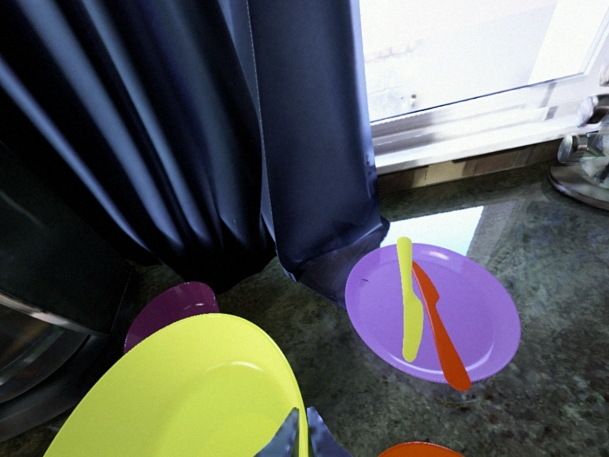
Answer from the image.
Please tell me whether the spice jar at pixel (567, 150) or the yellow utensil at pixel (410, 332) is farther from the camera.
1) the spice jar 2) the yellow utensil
1
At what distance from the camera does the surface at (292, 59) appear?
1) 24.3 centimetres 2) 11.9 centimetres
1
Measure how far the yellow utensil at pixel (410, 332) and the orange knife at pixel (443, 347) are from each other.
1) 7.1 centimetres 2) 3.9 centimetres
2
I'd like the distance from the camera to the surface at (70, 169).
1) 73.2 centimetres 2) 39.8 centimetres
2
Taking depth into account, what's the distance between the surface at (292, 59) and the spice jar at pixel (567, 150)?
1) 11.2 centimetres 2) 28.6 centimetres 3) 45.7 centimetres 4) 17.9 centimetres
3
